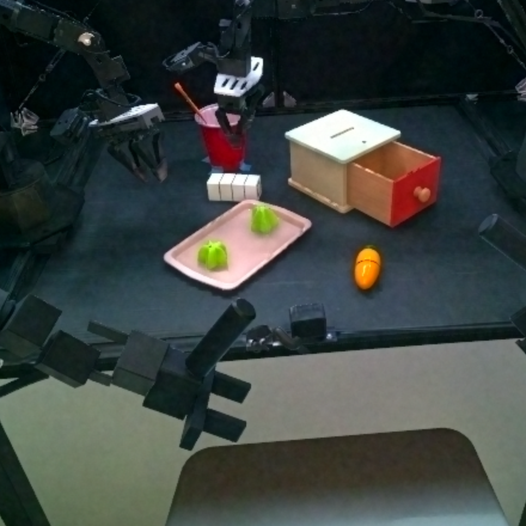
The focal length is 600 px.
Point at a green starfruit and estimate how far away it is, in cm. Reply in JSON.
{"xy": [262, 219], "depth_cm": 98.4}
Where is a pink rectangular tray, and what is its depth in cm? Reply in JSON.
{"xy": [255, 256], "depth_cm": 94.7}
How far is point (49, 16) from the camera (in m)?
0.855
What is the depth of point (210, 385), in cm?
54.5
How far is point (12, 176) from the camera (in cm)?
97.1
